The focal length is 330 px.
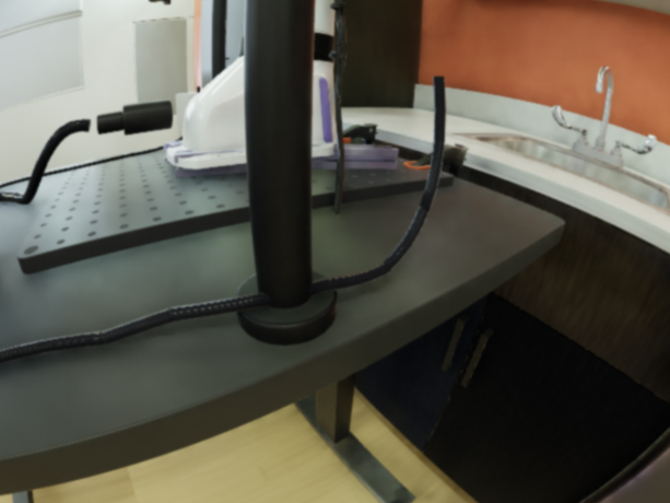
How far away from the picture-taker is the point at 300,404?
2.993ft

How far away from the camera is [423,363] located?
67.0 cm

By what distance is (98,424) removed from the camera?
8.4cm

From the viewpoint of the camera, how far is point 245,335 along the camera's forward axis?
13.8 centimetres

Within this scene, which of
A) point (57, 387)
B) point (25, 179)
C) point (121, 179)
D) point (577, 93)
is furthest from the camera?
point (577, 93)

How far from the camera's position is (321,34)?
1.015 ft

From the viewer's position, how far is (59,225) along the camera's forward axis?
196 mm

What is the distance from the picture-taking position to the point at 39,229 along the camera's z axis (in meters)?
0.19

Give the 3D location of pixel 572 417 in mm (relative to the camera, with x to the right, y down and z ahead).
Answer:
(380, 268, 384)

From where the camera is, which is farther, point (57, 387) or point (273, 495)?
point (273, 495)

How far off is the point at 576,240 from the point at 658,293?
0.14 m

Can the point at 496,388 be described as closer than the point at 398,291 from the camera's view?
No

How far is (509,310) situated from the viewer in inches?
18.15

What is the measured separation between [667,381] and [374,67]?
117.5 centimetres

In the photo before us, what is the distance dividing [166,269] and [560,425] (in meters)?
0.60

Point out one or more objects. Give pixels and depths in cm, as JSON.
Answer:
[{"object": "faucet spout", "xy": [607, 105], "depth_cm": 56.7}]

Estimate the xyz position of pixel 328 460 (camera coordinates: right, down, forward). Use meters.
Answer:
(-0.021, 0.617, 0.833)

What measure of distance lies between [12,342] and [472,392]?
0.67m
